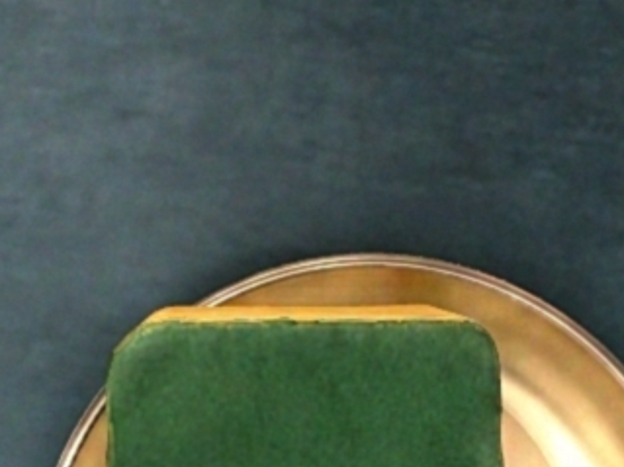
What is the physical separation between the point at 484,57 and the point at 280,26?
0.049m

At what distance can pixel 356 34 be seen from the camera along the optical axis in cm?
14.0

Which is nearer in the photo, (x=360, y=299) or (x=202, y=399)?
(x=202, y=399)

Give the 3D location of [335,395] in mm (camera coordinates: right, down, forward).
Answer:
(4, 27, 96)

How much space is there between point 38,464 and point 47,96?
86mm

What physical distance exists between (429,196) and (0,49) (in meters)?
0.108

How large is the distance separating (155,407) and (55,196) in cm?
6.8

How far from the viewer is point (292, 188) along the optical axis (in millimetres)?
137

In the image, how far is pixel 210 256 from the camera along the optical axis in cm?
13.5

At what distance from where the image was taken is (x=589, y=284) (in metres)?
0.136

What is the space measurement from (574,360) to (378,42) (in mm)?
85

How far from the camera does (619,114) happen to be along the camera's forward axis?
13.9cm

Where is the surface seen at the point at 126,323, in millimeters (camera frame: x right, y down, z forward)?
(-43, 21, 134)

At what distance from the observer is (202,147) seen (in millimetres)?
137

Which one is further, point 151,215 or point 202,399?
point 151,215

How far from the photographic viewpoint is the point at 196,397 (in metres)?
0.092

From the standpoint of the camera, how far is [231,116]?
0.138 metres

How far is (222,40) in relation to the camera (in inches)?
5.49

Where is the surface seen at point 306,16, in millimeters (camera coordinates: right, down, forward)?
(-2, -52, 140)

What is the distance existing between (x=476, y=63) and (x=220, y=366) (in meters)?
0.095
